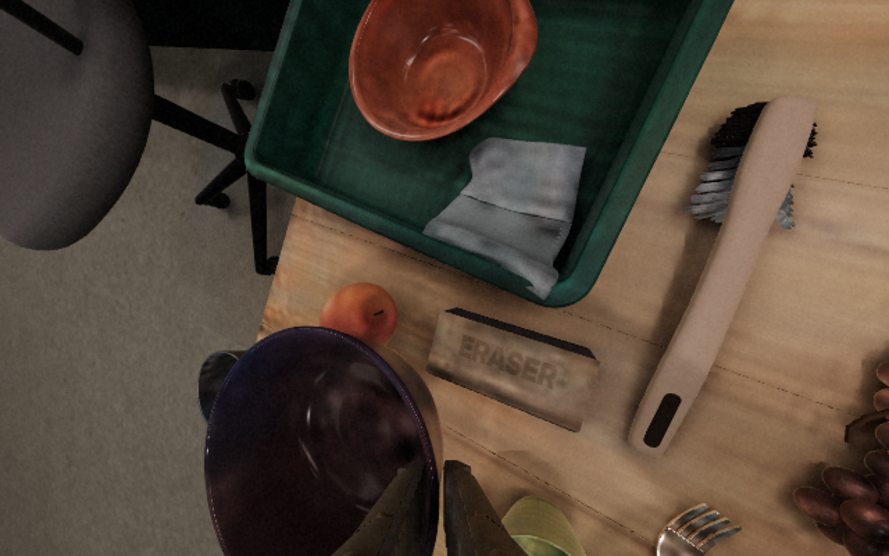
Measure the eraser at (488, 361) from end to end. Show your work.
Physical size ≈ 12.8 cm
Edge pixels: (432, 344), (591, 393)
Size in pixels = sqrt((591 - 432)^2 + (393 - 344)^2) = 166 px
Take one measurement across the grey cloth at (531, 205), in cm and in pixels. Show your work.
Physical size ≈ 10.2 cm
Edge pixels: (472, 173), (570, 227)
Size in pixels = sqrt((570 - 472)^2 + (227 - 173)^2) = 112 px
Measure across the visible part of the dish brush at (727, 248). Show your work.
Physical size ≈ 26.2 cm
Edge pixels: (647, 455), (787, 96)
Size in pixels = sqrt((787 - 647)^2 + (455 - 96)^2) = 385 px
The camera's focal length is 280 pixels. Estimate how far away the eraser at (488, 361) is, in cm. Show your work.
Depth = focal length * physical size / size in pixels = 280 * 12.8 / 166 = 21.6 cm
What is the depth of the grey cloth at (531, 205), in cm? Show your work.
Depth = focal length * physical size / size in pixels = 280 * 10.2 / 112 = 25.5 cm
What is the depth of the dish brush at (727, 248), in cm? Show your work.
Depth = focal length * physical size / size in pixels = 280 * 26.2 / 385 = 19.1 cm
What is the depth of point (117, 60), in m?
0.378
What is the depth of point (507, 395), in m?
0.223
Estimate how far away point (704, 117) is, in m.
0.218
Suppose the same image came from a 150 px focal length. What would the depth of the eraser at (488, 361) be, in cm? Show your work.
Depth = focal length * physical size / size in pixels = 150 * 12.8 / 166 = 11.6 cm
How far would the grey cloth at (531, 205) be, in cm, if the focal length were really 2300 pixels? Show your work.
Depth = focal length * physical size / size in pixels = 2300 * 10.2 / 112 = 209.5 cm
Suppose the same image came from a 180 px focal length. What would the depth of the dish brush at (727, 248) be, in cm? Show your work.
Depth = focal length * physical size / size in pixels = 180 * 26.2 / 385 = 12.2 cm
